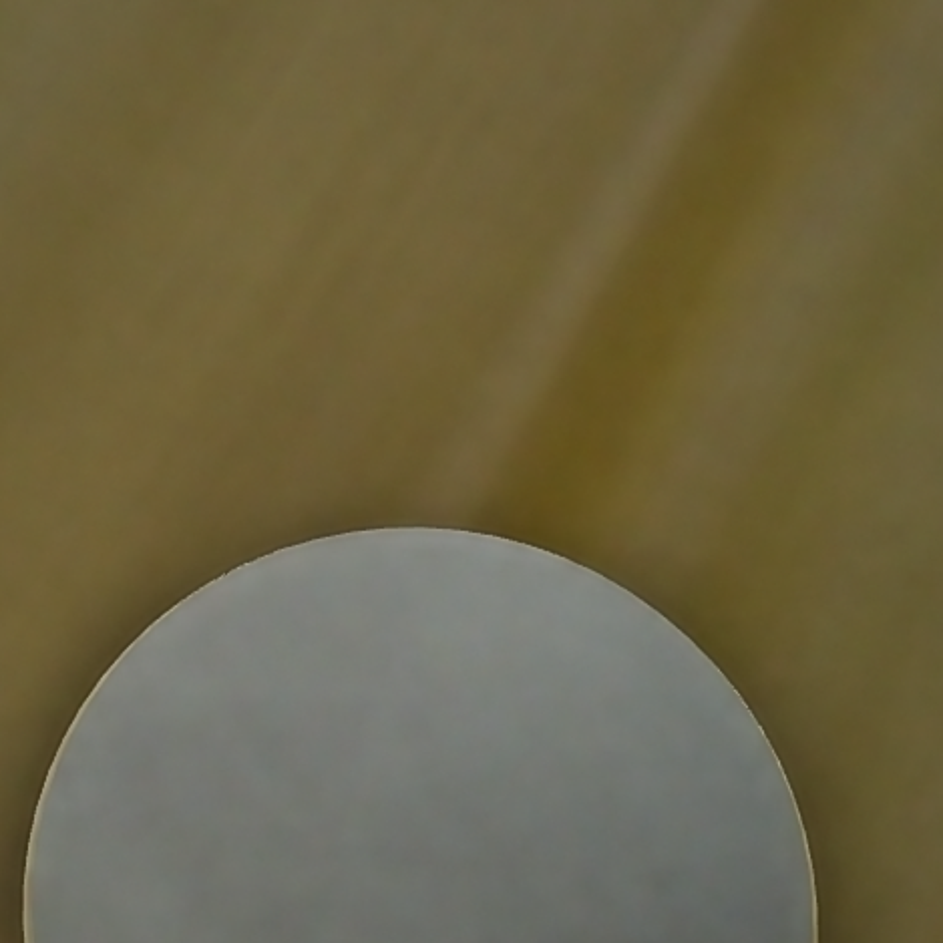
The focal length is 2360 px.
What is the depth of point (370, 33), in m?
0.147
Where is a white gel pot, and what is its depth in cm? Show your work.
Location: (509, 863)
Endpoints: (24, 912), (815, 912)
Size in pixels = 815 - 24 = 791 px
True size ≈ 3.3 cm
Distance from the camera = focal length * true size / size in pixels = 2360 * 3.3 / 791 = 9.8 cm
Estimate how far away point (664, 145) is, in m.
0.144
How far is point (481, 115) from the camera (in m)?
0.145
